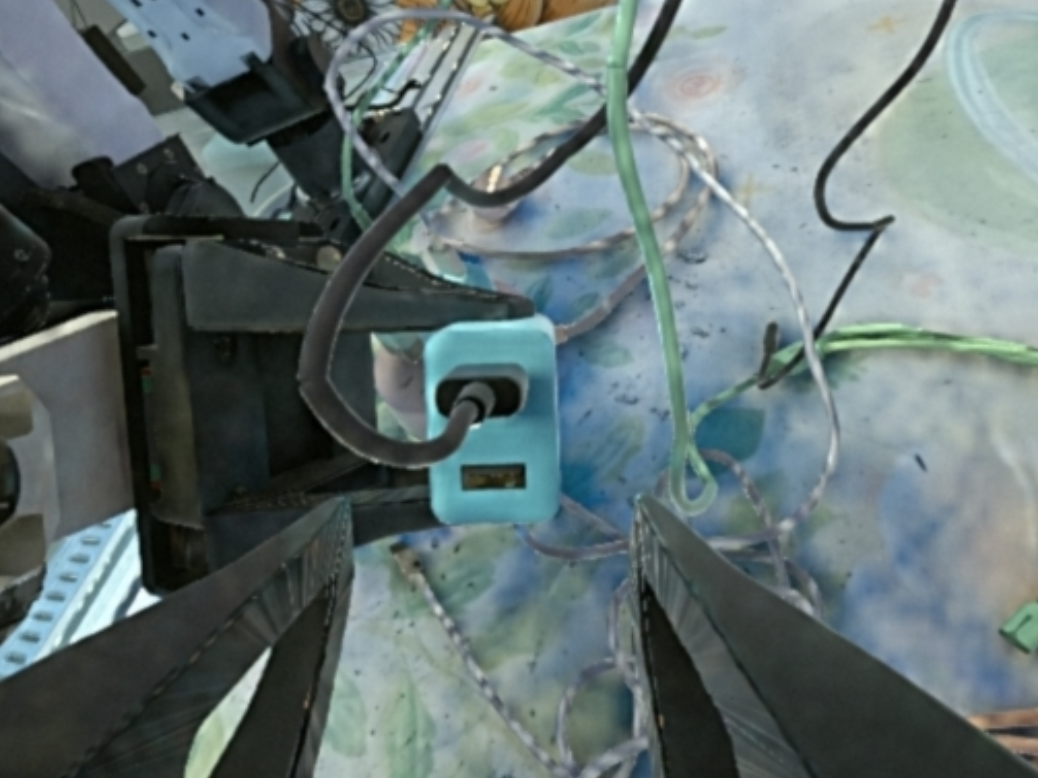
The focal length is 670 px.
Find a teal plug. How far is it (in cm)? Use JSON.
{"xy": [516, 452], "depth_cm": 13.3}
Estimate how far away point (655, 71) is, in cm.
53.6
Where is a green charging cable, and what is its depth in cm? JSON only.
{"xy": [675, 391], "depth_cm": 15.3}
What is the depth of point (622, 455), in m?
0.310
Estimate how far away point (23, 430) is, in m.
0.124
